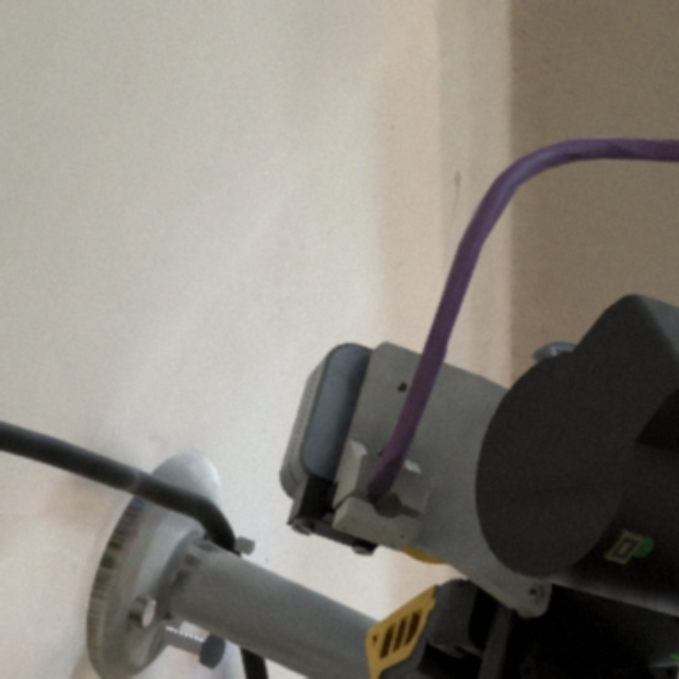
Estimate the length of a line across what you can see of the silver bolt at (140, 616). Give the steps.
Actual span ≈ 1.2 cm
Edge pixels: (136, 630), (148, 594)
Apparent span = √((148 - 136)² + (630 - 594)²) = 38 px
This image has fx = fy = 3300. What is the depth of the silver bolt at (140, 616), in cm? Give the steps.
Distance from the camera = focal length × actual span / apparent span = 3300 × 1.2 / 38 = 104.2 cm
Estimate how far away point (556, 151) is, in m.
0.878
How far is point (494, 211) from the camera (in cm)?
85.1
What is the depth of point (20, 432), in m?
0.885
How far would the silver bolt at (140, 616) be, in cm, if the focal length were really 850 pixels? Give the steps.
Distance from the camera = focal length × actual span / apparent span = 850 × 1.2 / 38 = 26.8 cm
